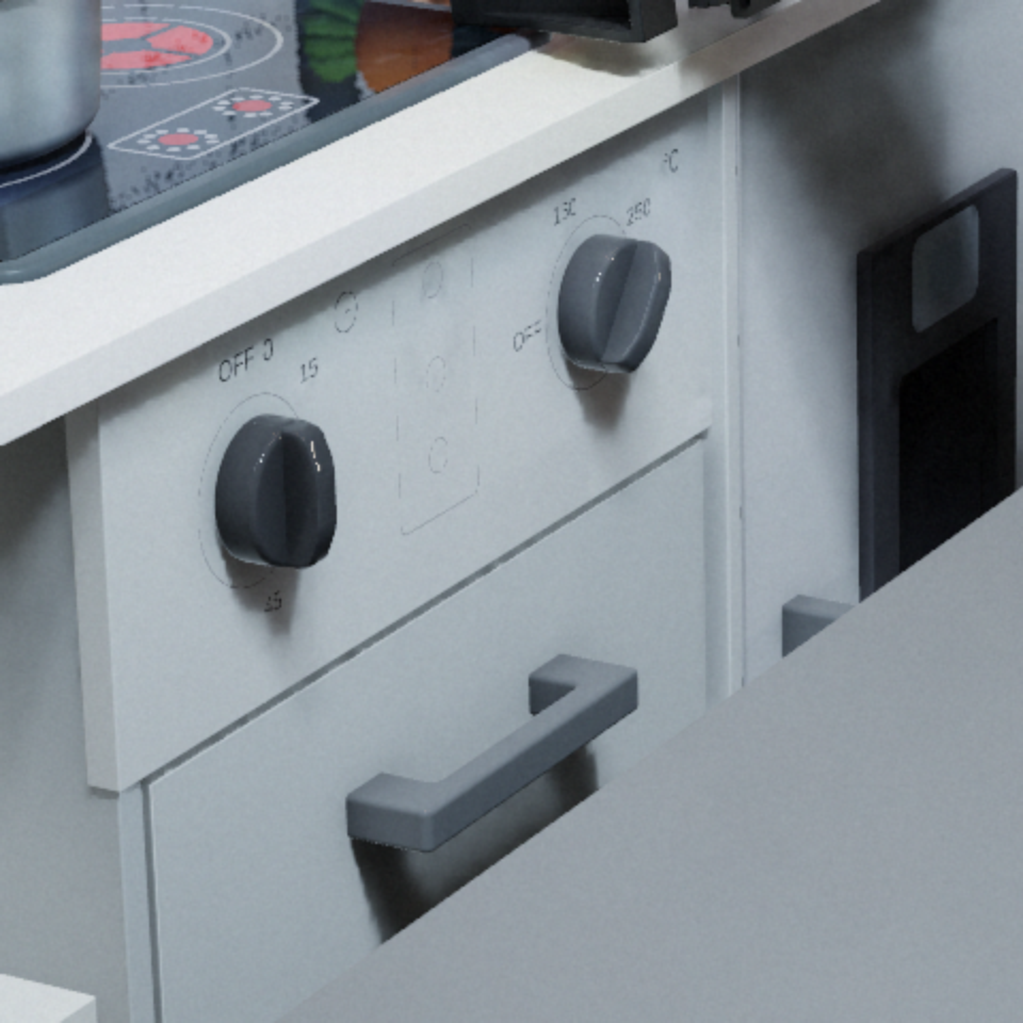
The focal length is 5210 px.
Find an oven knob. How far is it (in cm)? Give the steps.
Location: (616, 322)
Edge pixels: (597, 370), (626, 236)
Span in the image = √((626 - 597)² + (370 - 236)²) = 137 px
True span ≈ 4.0 cm
Depth = focal length · true span / span in the image = 5210 · 4.0 / 137 = 152.1 cm
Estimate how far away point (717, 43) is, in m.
1.54
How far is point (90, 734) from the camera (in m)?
1.33
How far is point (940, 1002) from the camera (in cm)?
119.6
